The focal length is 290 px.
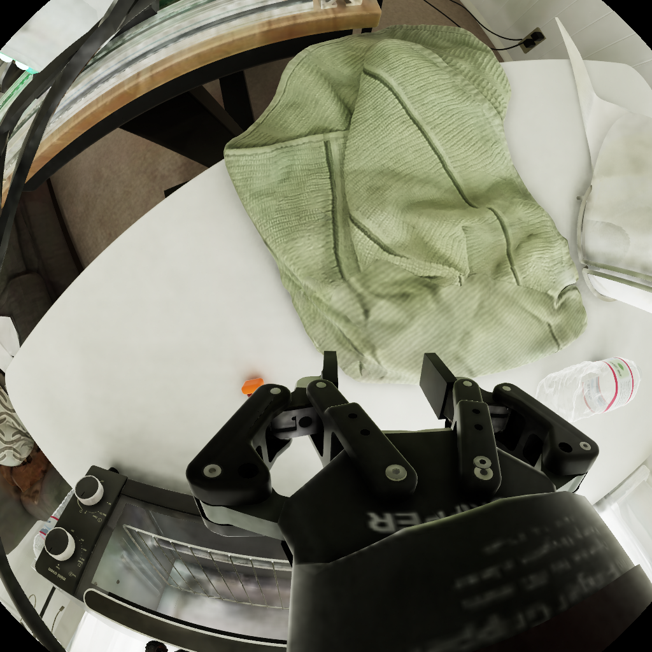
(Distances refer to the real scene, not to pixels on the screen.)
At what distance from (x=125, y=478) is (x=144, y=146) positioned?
1105 mm

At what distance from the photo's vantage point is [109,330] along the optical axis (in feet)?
0.82

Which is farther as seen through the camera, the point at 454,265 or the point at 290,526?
the point at 454,265

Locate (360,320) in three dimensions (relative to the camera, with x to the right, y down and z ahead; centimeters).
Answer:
(2.5, -0.4, 21.0)

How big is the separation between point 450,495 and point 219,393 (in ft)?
0.81

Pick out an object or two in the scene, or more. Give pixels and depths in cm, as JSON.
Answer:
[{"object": "empty plastic bottle", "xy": [558, 388], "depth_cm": 22.5}, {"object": "green cloth", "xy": [353, 204], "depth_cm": 18.8}]

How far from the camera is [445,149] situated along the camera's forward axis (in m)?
0.18

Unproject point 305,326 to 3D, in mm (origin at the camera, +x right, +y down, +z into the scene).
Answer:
(-17, 0, 238)

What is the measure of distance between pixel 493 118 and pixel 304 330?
240 millimetres

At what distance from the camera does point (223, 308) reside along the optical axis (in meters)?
0.24

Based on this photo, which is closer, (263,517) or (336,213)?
(263,517)

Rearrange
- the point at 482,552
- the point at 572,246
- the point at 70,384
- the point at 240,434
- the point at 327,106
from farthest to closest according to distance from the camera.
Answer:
the point at 70,384, the point at 572,246, the point at 327,106, the point at 240,434, the point at 482,552

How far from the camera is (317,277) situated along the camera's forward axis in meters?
0.20

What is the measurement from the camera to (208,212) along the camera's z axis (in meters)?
0.22

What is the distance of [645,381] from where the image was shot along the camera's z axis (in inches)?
10.67

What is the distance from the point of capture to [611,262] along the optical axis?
17.1 centimetres

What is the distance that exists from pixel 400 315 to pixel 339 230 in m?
0.07

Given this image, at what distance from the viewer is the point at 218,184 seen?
0.21 m
